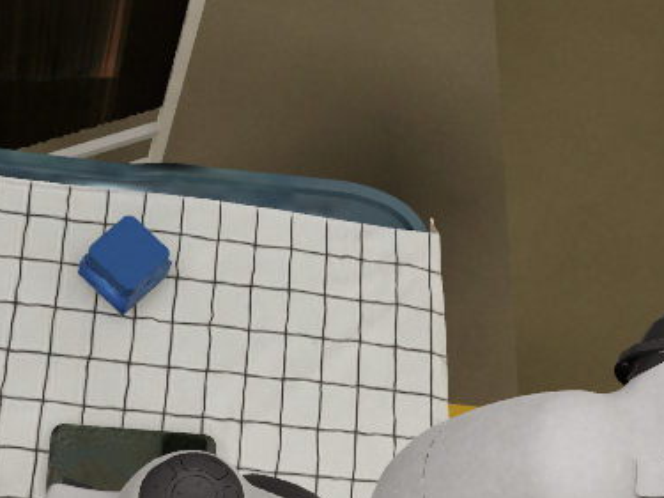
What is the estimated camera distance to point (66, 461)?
1.388 meters

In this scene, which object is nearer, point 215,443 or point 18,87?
point 215,443

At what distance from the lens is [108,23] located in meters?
1.878

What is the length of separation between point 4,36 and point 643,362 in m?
1.151

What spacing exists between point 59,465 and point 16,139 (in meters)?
0.771

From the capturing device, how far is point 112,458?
139.9 cm

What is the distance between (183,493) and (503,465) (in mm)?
285

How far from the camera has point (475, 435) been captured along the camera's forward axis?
33.83 inches

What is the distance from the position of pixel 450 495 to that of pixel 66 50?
1.179m

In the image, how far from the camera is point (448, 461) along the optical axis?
866mm

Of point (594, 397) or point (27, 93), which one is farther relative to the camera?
point (27, 93)

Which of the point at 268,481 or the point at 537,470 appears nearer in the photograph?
the point at 537,470

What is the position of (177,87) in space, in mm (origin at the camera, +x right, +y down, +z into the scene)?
(-215, -225, 2098)

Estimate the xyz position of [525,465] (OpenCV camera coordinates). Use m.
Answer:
(0.105, 0.118, 0.818)

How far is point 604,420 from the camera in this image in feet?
2.714

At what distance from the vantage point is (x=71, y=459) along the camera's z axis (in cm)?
139.0

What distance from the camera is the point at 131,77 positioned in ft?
6.665
